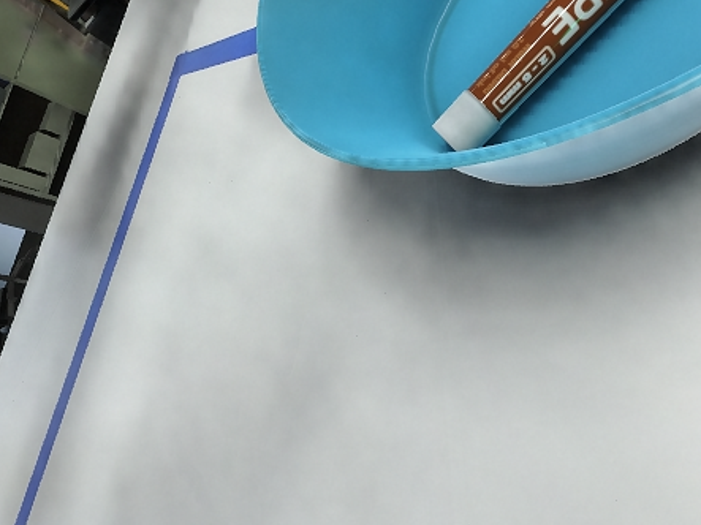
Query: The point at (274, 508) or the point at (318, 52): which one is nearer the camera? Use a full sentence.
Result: Between the point at (274, 508) and the point at (318, 52), the one closer to the camera is the point at (318, 52).
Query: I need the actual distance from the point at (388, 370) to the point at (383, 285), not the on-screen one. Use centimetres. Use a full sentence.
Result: Taking depth into account, the point at (388, 370) and the point at (383, 285) are 3.4 centimetres apart.
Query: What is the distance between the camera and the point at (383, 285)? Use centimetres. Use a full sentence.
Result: In camera coordinates, the point at (383, 285) has a depth of 16.0 centimetres.
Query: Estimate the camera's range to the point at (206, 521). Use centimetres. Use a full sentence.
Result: From the viewpoint of this photo, the point at (206, 521) is 19.9 centimetres away.
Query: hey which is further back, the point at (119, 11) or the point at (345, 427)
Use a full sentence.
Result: Of the two, the point at (119, 11) and the point at (345, 427), the farther is the point at (119, 11).
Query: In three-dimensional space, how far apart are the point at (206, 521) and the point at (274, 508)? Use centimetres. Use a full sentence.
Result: The point at (206, 521) and the point at (274, 508) sit about 5.0 centimetres from each other.
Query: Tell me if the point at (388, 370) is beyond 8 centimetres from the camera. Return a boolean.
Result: True
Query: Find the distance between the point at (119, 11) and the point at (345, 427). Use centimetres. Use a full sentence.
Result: The segment joining the point at (119, 11) and the point at (345, 427) has a length of 139.0 centimetres.
